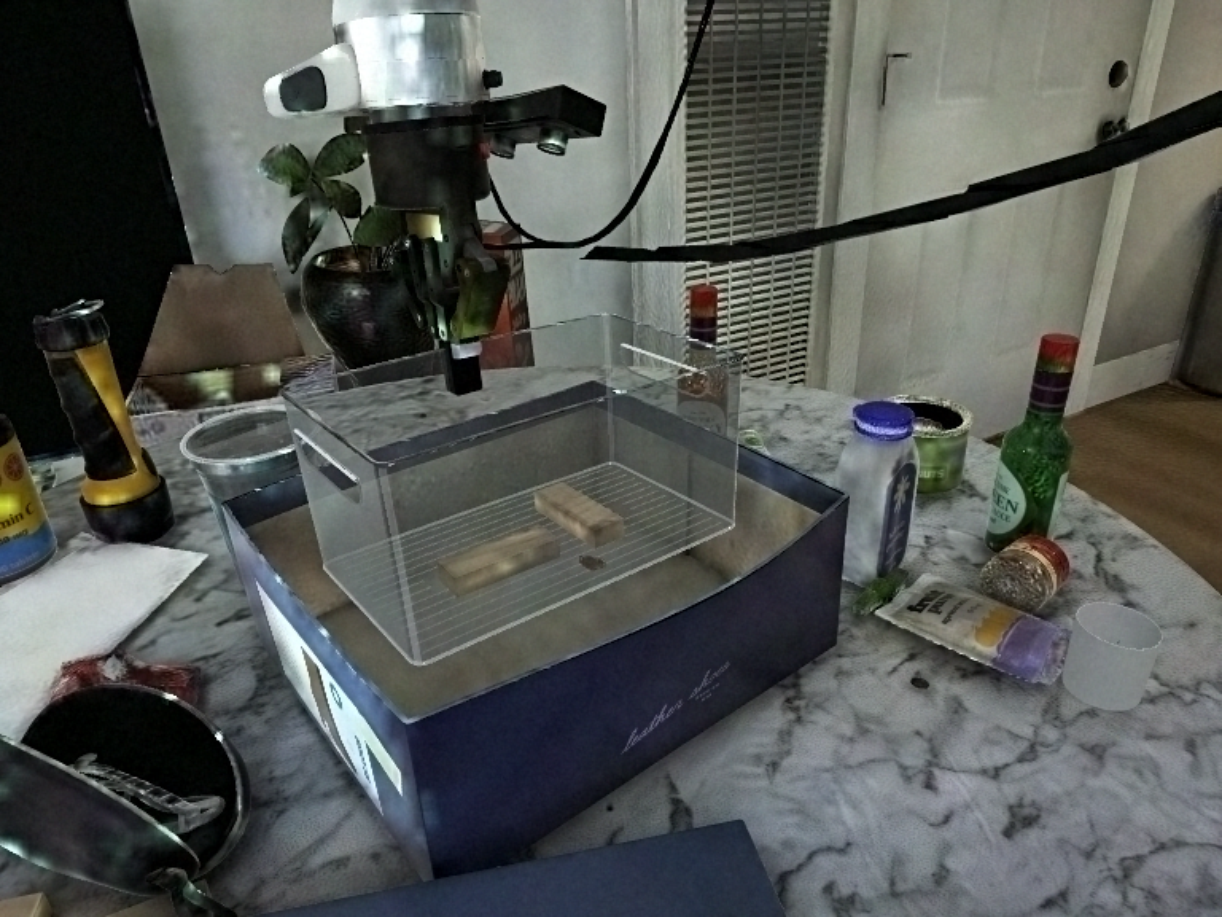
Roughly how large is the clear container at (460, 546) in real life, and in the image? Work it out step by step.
Real span ≈ 27.3 cm
Edge pixels: (317, 535), (738, 430)
Apparent span = √((738 - 317)² + (535 - 430)²) = 434 px
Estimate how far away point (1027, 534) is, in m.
0.659
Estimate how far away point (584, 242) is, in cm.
67.5
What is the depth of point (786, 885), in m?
0.424
